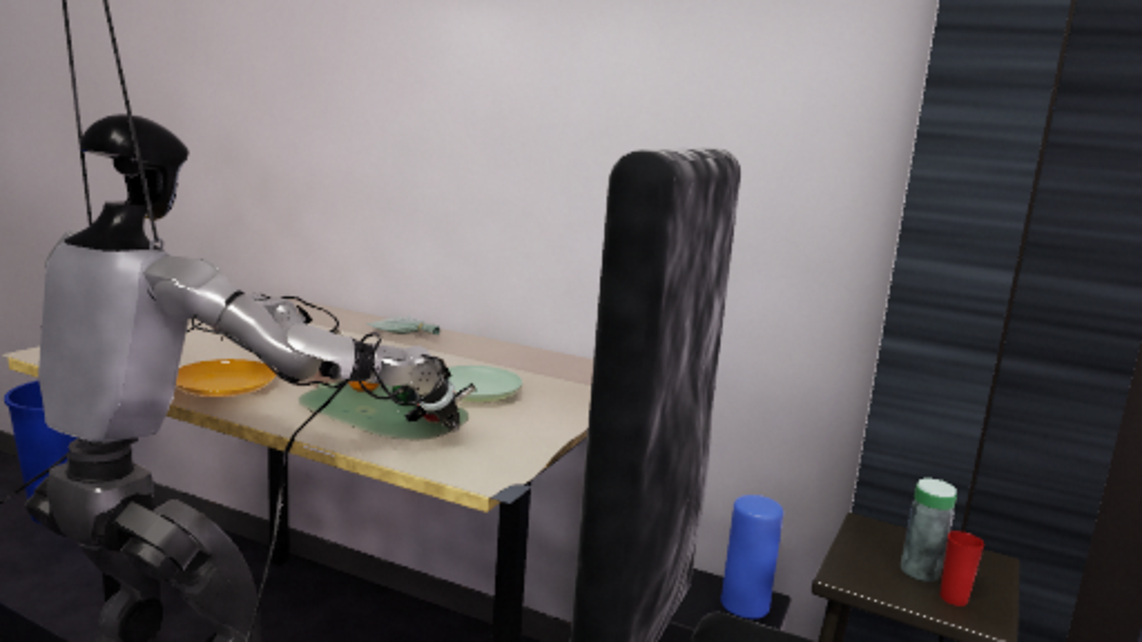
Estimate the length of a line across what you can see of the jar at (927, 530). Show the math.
True span ≈ 17.8 cm
Endpoints: (918, 579), (938, 479)
Span in pixels = √((938 - 918)² + (579 - 479)²) = 102 px
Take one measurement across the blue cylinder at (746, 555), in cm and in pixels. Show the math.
True span ≈ 9.8 cm
Endpoints: (727, 553), (775, 559)
Span in pixels = √((775 - 727)² + (559 - 553)²) = 48 px
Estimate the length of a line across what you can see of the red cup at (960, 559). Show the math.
True span ≈ 12.2 cm
Endpoints: (950, 603), (967, 533)
Span in pixels = √((967 - 950)² + (603 - 533)²) = 72 px
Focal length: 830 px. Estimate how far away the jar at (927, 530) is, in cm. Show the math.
Distance = focal length · true span / span in pixels = 830 · 17.8 / 102 = 144.8 cm
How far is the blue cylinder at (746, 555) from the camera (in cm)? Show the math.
Distance = focal length · true span / span in pixels = 830 · 9.8 / 48 = 169.5 cm
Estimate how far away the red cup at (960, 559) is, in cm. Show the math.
Distance = focal length · true span / span in pixels = 830 · 12.2 / 72 = 140.6 cm
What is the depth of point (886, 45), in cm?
160.8
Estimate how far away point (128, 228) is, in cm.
123.7
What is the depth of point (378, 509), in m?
2.376
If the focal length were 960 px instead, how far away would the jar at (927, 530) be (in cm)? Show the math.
Distance = focal length · true span / span in pixels = 960 · 17.8 / 102 = 167.5 cm
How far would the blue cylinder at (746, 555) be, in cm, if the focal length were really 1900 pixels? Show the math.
Distance = focal length · true span / span in pixels = 1900 · 9.8 / 48 = 387.9 cm
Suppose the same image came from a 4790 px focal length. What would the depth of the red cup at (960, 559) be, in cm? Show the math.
Distance = focal length · true span / span in pixels = 4790 · 12.2 / 72 = 811.6 cm
